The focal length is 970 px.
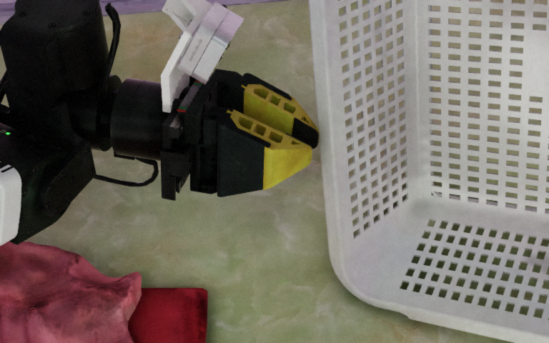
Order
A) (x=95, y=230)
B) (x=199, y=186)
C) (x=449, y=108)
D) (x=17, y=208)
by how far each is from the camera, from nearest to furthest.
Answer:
1. (x=17, y=208)
2. (x=199, y=186)
3. (x=449, y=108)
4. (x=95, y=230)

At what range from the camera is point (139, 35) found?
3.123 feet

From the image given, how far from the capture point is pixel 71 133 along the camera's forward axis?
671mm

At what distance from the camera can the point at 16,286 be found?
679 mm

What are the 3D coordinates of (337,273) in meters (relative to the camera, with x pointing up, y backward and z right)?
(-0.079, -0.747, 0.049)

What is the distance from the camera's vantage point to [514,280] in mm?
728

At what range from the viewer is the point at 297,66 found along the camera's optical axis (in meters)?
0.914

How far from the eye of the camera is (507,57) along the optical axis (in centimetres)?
71.6

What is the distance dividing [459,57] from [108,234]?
366 millimetres

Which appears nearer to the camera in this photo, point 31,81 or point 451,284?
point 31,81

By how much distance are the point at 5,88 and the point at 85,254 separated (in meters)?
0.181

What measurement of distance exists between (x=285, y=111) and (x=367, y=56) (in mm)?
244

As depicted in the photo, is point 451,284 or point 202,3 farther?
point 451,284

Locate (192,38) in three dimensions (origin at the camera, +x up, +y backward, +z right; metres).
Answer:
(0.087, -0.630, -0.053)

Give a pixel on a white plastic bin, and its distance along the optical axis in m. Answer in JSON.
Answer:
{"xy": [372, 261], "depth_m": 0.761}

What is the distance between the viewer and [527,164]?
2.711ft

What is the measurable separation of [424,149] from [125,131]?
0.248 meters

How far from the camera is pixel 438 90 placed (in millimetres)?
885
